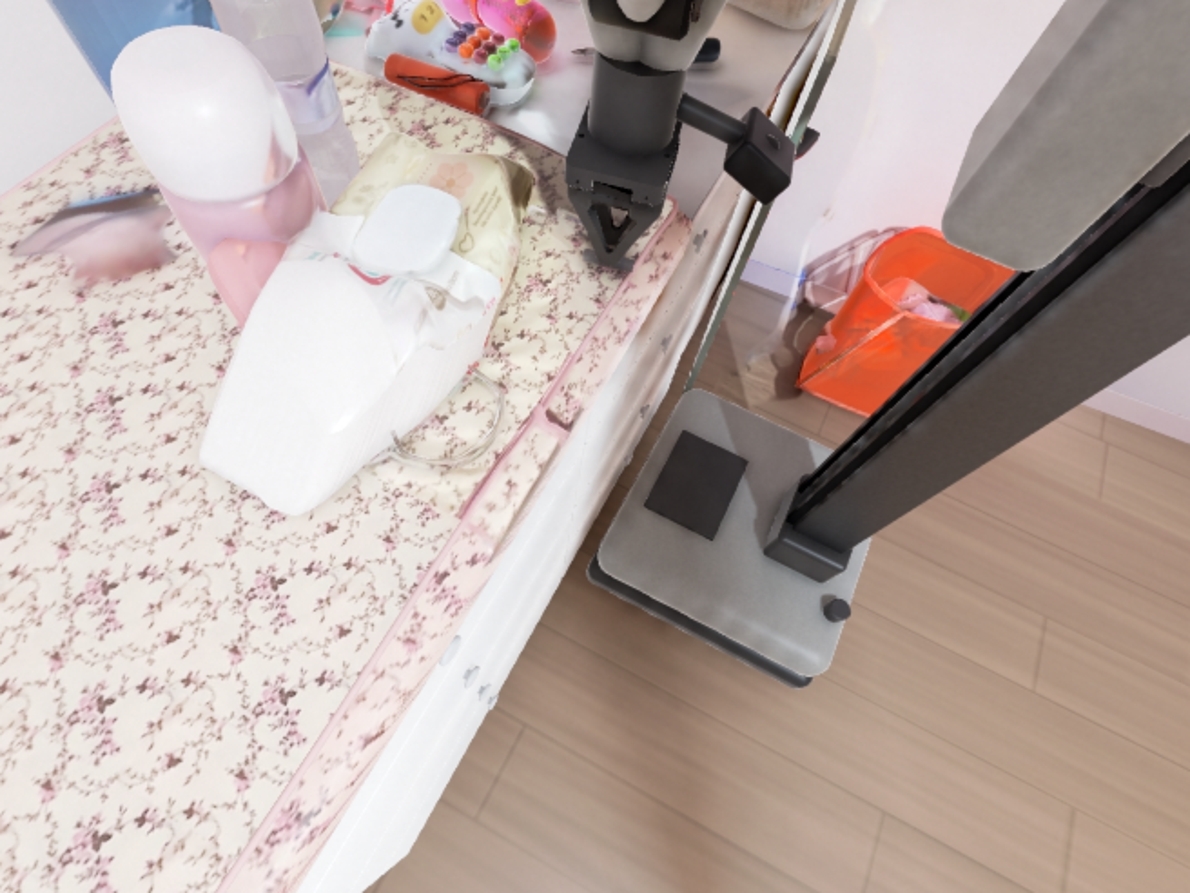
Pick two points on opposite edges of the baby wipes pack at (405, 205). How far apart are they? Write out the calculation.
Real span ≈ 13.2 cm
Opposite edges: (343, 191), (520, 232)
Apparent span = √((520 - 343)² + (232 - 191)²) = 182 px
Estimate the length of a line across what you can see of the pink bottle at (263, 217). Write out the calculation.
Real span ≈ 9.5 cm
Opposite edges: (199, 254), (319, 186)
Apparent span = √((319 - 199)² + (254 - 186)²) = 138 px
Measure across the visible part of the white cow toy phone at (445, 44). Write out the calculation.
Real span ≈ 16.3 cm
Opposite edges: (381, 19), (533, 78)
Apparent span = √((533 - 381)² + (78 - 19)²) = 163 px
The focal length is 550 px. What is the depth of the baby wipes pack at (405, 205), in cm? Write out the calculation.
Distance from the camera = focal length · real span / apparent span = 550 · 13.2 / 182 = 39.9 cm
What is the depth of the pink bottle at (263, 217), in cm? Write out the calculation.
Distance from the camera = focal length · real span / apparent span = 550 · 9.5 / 138 = 37.9 cm
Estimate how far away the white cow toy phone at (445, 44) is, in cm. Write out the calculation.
Distance from the camera = focal length · real span / apparent span = 550 · 16.3 / 163 = 55.0 cm
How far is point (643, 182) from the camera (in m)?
0.34
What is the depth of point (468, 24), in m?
0.56
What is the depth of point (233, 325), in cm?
42.3
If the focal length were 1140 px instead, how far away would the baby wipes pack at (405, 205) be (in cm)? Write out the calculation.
Distance from the camera = focal length · real span / apparent span = 1140 · 13.2 / 182 = 82.7 cm
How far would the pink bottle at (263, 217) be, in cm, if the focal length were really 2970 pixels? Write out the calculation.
Distance from the camera = focal length · real span / apparent span = 2970 · 9.5 / 138 = 204.5 cm
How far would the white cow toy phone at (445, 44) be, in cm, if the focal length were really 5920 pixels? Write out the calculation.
Distance from the camera = focal length · real span / apparent span = 5920 · 16.3 / 163 = 592.0 cm
